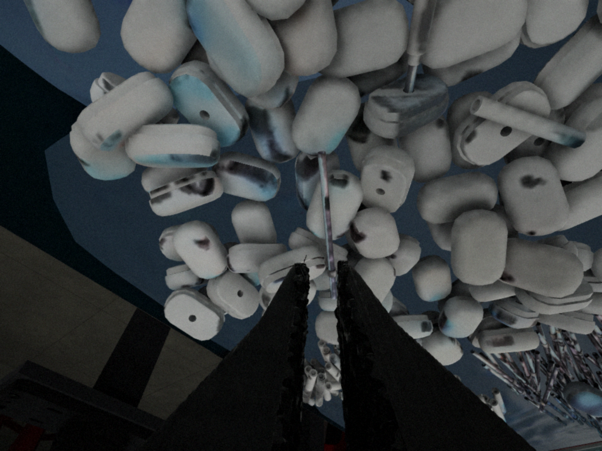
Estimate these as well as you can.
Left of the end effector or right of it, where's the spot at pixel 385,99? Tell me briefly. Right, that's it.
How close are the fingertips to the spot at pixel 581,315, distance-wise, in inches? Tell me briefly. 6.8 inches in a straight line.
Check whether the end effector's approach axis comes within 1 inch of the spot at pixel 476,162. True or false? false
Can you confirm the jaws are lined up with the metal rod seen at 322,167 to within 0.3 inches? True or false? false
